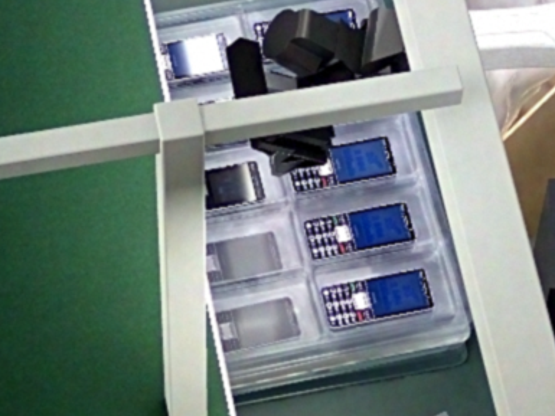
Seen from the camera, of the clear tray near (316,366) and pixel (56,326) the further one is the clear tray near (316,366).
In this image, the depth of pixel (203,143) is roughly 2.28 m.
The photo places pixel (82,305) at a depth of 2.81 m.
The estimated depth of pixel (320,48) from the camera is 3.05 m.
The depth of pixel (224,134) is 2.29 m.
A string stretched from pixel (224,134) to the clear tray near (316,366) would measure 0.97 m.
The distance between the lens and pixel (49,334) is 2.80 m.
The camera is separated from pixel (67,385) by 2.78 m.
